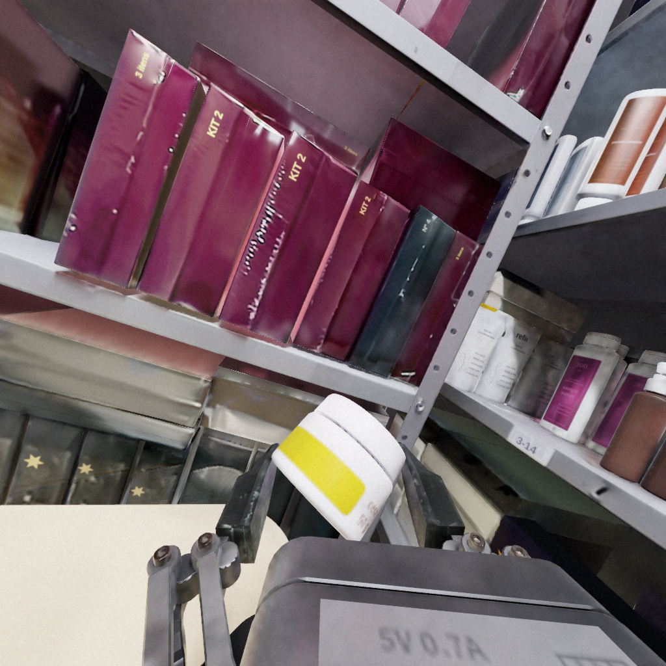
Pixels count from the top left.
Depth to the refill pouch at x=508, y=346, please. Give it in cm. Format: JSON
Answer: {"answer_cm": 57.9}
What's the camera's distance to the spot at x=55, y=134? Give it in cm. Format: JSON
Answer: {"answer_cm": 31.7}
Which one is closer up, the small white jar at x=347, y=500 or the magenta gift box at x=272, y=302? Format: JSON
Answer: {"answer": "small white jar"}
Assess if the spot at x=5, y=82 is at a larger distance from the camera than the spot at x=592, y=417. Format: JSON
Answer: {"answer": false}
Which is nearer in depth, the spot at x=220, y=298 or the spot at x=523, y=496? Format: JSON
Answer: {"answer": "spot at x=220, y=298"}
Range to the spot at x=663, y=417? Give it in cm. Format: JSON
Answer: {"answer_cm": 31.8}
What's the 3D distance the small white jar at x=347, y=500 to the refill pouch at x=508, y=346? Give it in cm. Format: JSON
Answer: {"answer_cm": 59.8}
